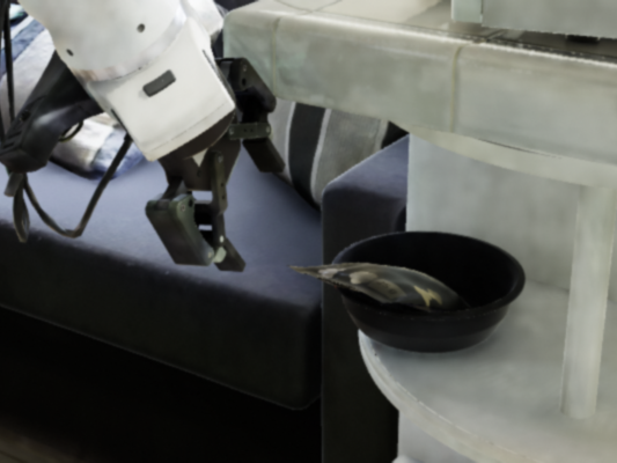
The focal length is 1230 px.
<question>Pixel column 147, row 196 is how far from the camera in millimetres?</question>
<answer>1916</answer>
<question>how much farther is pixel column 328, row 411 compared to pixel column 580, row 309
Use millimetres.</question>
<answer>655</answer>
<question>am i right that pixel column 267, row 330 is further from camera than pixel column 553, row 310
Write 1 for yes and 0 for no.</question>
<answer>1</answer>
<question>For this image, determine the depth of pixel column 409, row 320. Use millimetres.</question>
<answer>1082</answer>
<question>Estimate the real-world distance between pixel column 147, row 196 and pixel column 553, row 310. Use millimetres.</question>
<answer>884</answer>
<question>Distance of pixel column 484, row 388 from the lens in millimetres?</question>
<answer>1062</answer>
